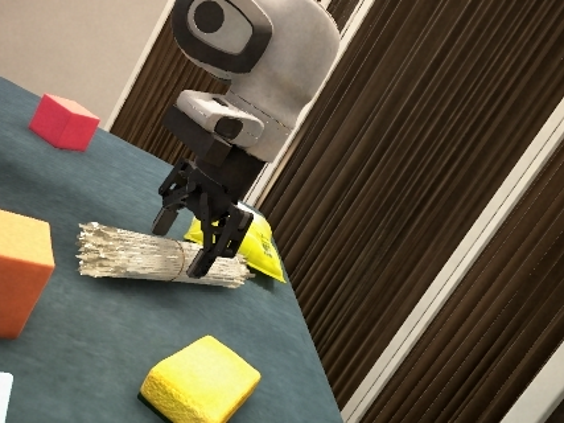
**Question:** how far is the red cube at column 48, row 120 from the spot at column 484, row 98 in real life
1: 26.7 cm 2: 14.9 cm 3: 47.8 cm 4: 85.6 cm
**Answer:** 4

**Question:** Could you estimate how far the spot at column 227, row 124 is from the camera?
1: 81.5 cm 2: 25.7 cm 3: 14.4 cm 4: 45.7 cm
**Answer:** 4

**Question:** The yellow sponge at column 209, row 369 or the red cube at column 48, row 120, which one's closer?
1: the red cube 2: the yellow sponge
**Answer:** 2

**Question:** Which is nearer to us in this shot, the spot at column 321, row 185 or the spot at column 484, row 98?
1: the spot at column 321, row 185 2: the spot at column 484, row 98
**Answer:** 2

**Question:** Compare the spot at column 246, row 222 with the spot at column 325, row 286: which one is closer to the camera?
1: the spot at column 246, row 222 2: the spot at column 325, row 286
**Answer:** 1

